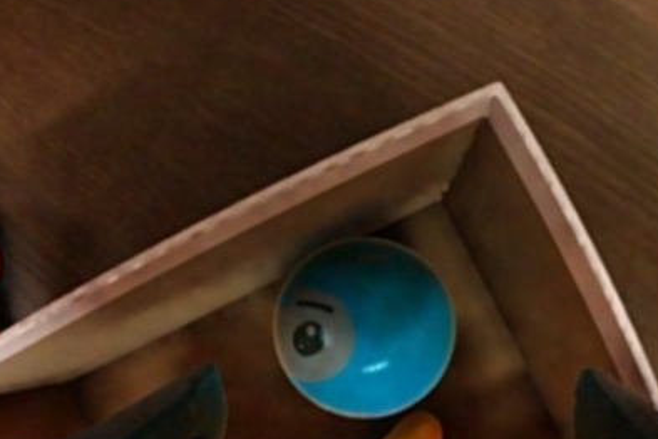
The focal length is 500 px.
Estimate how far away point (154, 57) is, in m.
0.206
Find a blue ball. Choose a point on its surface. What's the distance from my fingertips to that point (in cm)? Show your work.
Where the fingertips would meet: at (399, 414), depth ≈ 9.1 cm
Blue ball: at (369, 346), depth ≈ 13.0 cm
Ahead = object depth - fingertip depth = 13.0 - 9.1 = 3.9 cm
Right of the fingertips ≈ -0.7 cm
Down from the fingertips ≈ -0.3 cm
Straight-line distance = √(ahead² + right² + down²) = √(3.9² + (-0.7)² + (-0.3)²) = 4.0 cm
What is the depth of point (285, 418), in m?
0.180
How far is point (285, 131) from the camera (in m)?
0.202
